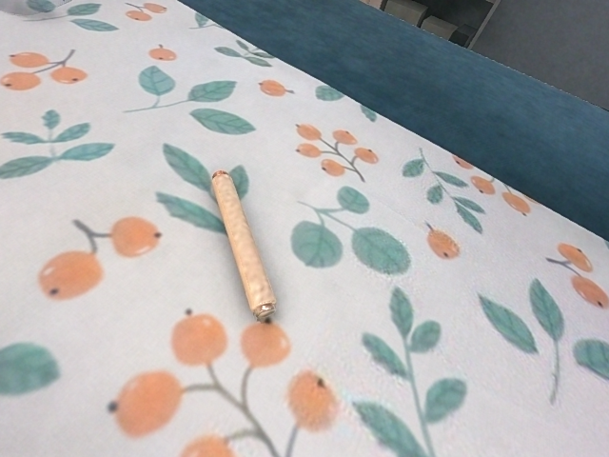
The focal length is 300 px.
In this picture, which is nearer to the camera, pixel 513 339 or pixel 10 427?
pixel 10 427

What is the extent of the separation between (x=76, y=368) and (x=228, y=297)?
60mm

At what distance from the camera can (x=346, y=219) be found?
7.23 inches

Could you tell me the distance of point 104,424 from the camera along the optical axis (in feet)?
0.322

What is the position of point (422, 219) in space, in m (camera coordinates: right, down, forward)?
(0.078, -0.006, 0.200)

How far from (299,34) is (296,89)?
0.139 m

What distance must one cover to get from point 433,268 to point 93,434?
170 mm

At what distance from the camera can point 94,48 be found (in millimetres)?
237

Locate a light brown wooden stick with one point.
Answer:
(254, 287)

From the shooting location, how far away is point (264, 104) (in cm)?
24.3

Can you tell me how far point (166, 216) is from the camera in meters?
0.155

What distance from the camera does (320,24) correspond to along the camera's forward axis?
39.9cm

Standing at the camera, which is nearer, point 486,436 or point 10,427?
point 10,427

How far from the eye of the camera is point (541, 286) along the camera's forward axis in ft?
0.613

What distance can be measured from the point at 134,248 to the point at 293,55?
10.73 inches

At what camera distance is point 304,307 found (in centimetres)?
14.1

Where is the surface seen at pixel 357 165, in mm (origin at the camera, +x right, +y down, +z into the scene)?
(39, -47, 220)

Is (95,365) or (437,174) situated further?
(437,174)
